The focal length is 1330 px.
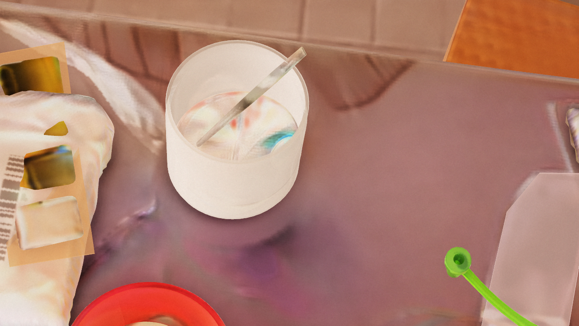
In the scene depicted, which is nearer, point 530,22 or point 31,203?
point 31,203

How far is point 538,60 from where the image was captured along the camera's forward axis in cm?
130.1

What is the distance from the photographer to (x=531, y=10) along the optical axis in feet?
4.36

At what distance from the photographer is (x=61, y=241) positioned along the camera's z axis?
0.85 metres

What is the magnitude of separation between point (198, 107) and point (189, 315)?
0.14m

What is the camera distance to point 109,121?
90.4 cm

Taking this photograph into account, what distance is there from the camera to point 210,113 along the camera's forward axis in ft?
2.93

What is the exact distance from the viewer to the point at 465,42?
130.8cm

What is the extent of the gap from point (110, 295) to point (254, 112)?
16.1 centimetres

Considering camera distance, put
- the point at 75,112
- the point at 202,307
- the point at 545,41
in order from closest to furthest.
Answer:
the point at 202,307 → the point at 75,112 → the point at 545,41

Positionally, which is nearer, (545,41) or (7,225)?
(7,225)

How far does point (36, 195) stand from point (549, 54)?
2.045ft

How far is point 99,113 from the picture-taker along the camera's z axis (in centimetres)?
89.6

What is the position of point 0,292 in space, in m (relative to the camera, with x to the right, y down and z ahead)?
(-0.183, 0.082, 0.838)

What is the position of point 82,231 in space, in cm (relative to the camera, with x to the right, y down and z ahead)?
(-13.3, 4.4, 85.0)

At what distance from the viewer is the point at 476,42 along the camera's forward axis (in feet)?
4.29

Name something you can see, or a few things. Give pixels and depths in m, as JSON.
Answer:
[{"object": "long metal utensil", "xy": [277, 73], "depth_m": 0.849}, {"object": "flat tan packaging", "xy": [62, 225], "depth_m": 0.850}]
